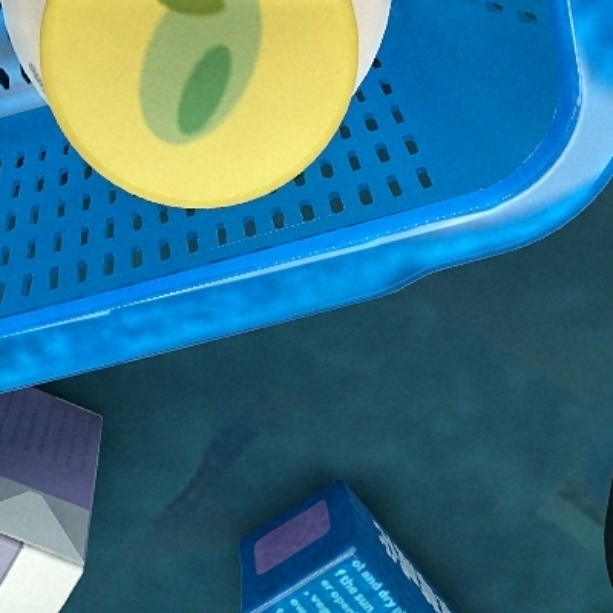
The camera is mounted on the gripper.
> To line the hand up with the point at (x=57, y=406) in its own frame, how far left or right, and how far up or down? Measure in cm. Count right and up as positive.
[-6.3, -15.3]
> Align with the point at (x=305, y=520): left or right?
right
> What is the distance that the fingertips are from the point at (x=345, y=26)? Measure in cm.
6.2
